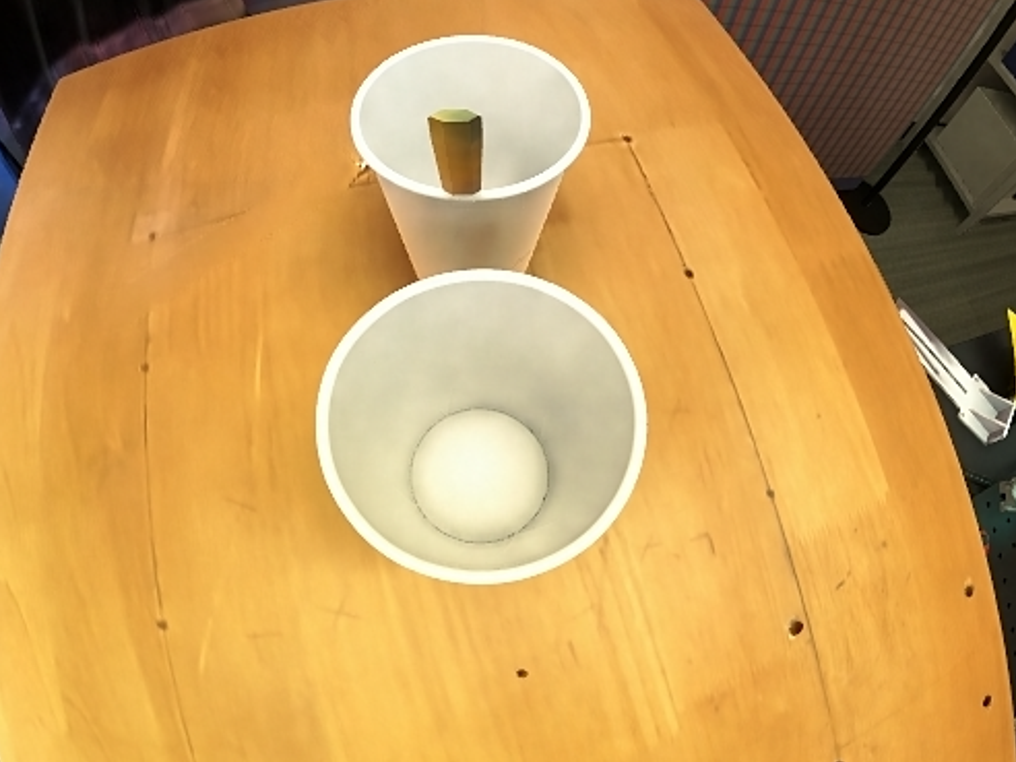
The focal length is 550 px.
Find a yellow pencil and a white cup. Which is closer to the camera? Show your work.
Yellow pencil: pixel (457, 153), depth ~ 13.3 cm
White cup: pixel (535, 411), depth ~ 22.7 cm
Depths: 13.3 < 22.7
Answer: yellow pencil
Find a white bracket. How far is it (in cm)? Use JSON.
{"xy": [986, 416], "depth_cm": 37.9}
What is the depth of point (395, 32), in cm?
37.9
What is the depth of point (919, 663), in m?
0.200
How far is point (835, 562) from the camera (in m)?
0.228
